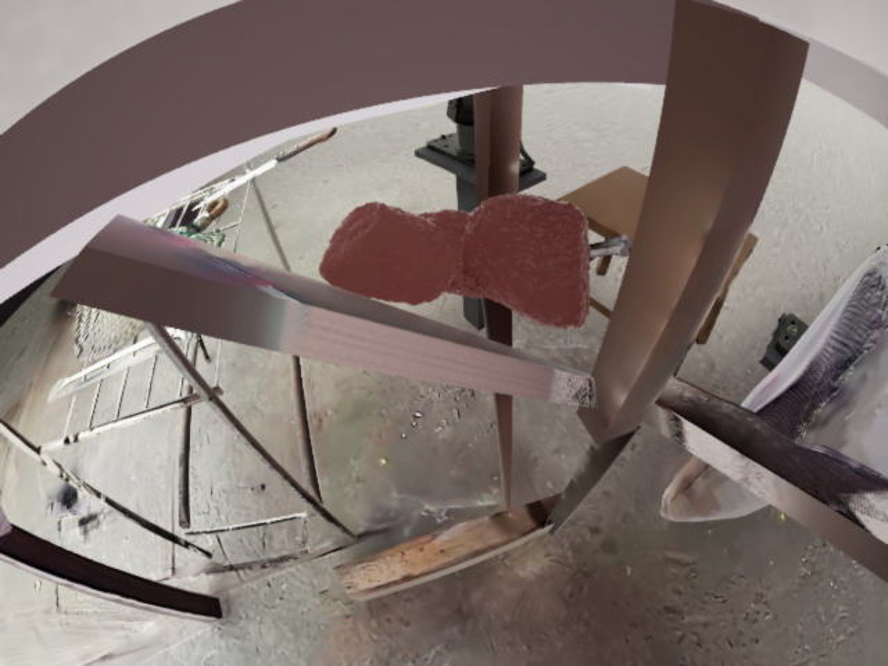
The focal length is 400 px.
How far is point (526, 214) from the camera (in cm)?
16.2
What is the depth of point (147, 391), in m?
0.320
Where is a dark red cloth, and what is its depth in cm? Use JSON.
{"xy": [532, 239], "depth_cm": 15.9}
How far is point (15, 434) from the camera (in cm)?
23.2
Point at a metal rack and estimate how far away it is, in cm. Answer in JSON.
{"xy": [189, 372], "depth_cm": 27.1}
